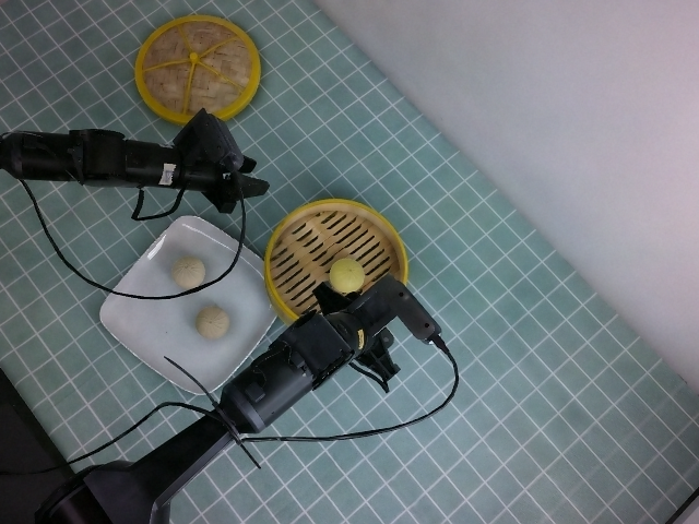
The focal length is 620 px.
Q1. The yellow bun at (x=350, y=275) from the bamboo steamer lid at (x=181, y=75), distance?
A1. 47.3 cm

Q2. Along the viewing direction, how far away is the bamboo steamer lid at (x=181, y=75)?
A2. 107.7 cm

Q3. Quick one: depth of the yellow bun at (x=350, y=275)?
A3. 93.8 cm

Q4. From where this photo was taken, how far away is the surface at (x=695, y=239)?
A4. 76.0 cm

Q5. State how much farther from the camera the surface at (x=319, y=263) is than the surface at (x=153, y=500).
A5. 43.7 cm

Q6. The surface at (x=129, y=485) is it farther from camera than the surface at (x=348, y=219)? Return a boolean.
A6. False

Q7. Give the depth of the surface at (x=259, y=296) relative to the camera.
A7. 99.6 cm

Q8. Tell me how far into the scene the surface at (x=326, y=380) sits, measured from the camera.
A8. 59.9 cm

